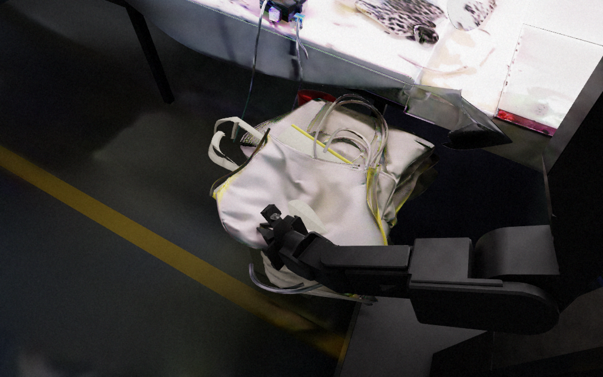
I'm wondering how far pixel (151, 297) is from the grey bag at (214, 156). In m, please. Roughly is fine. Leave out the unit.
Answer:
0.6
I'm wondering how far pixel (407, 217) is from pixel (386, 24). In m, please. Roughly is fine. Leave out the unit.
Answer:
0.8
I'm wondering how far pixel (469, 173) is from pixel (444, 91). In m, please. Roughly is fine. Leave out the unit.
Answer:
0.9
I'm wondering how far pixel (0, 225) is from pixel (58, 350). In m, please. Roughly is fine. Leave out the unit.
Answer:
0.6
